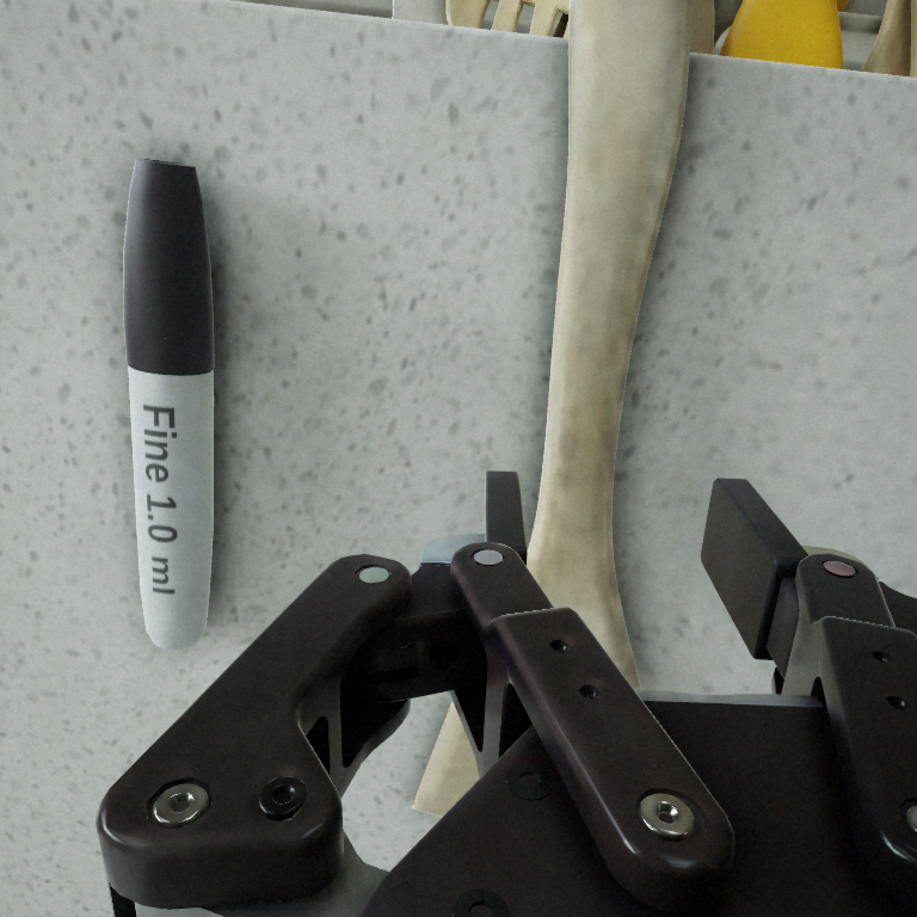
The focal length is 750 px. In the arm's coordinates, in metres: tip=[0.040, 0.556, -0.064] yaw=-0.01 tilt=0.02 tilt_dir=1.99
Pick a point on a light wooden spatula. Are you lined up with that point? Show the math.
Light wooden spatula: at (573, 527)
Going straight down, the gripper lands at: (587, 457)
Offset right in the image ~ -0.002 m
Offset up in the image ~ -0.021 m
Image right, in the arm's axes = (cos(yaw), sin(yaw)) = (cos(-0.01), sin(-0.01)) = (1.000, -0.010)
Image up, in the arm's axes = (-sin(yaw), cos(yaw)) = (0.010, 1.000)
Move = offset right * image right + offset up * image up = -0.002 * (1.000, -0.010) + (-0.021) * (0.010, 1.000) = (-0.002, -0.021) m
Goal = tip + move = (0.040, 0.556) + (-0.002, -0.021) = (0.038, 0.535) m
Distance to move = sqrt((-0.002)**2 + (-0.021)**2) = 0.021 m
Lined up (within 0.02 m)? 0.021 >= 0.02, so no
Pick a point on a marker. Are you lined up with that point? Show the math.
Marker: at (165, 551)
Going straight down, the gripper lands at: (587, 457)
Offset right in the image ~ -0.118 m
Offset up in the image ~ -0.032 m
Image right, in the arm's axes = (cos(yaw), sin(yaw)) = (cos(-0.01), sin(-0.01)) = (1.000, -0.010)
Image up, in the arm's axes = (-sin(yaw), cos(yaw)) = (0.010, 1.000)
Move = offset right * image right + offset up * image up = -0.118 * (1.000, -0.010) + (-0.032) * (0.010, 1.000) = (-0.118, -0.031) m
Goal = tip + move = (0.040, 0.556) + (-0.118, -0.031) = (-0.078, 0.525) m
Distance to move = sqrt((-0.118)**2 + (-0.031)**2) = 0.122 m
Lined up (within 0.02 m)? 0.122 >= 0.02, so no
